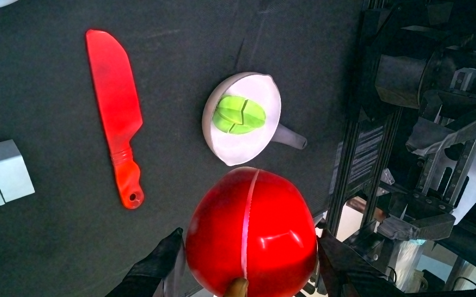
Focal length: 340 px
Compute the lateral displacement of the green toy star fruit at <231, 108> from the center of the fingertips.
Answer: 1.2 centimetres to the left.
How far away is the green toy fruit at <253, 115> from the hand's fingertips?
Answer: ~28.8 centimetres.
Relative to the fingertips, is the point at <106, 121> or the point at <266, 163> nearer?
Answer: The point at <106, 121>.
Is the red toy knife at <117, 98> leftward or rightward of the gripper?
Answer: Left.
